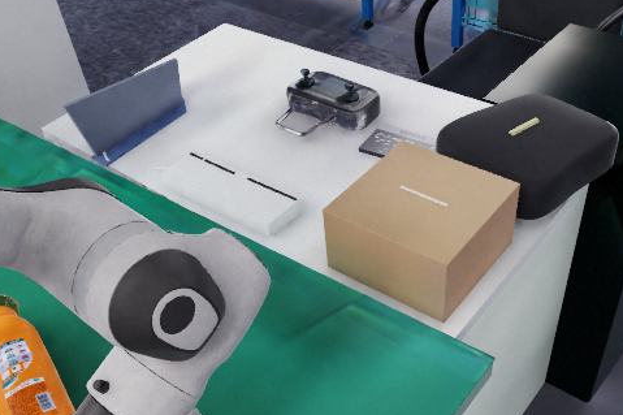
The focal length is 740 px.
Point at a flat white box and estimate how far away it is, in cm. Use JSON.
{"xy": [280, 210], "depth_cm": 123.4}
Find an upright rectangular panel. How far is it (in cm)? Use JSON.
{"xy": [133, 102], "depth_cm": 141.4}
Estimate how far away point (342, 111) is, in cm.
140.8
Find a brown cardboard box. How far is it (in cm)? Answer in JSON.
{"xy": [407, 255], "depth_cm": 102.1}
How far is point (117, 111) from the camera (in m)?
1.40
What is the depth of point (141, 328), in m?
0.54
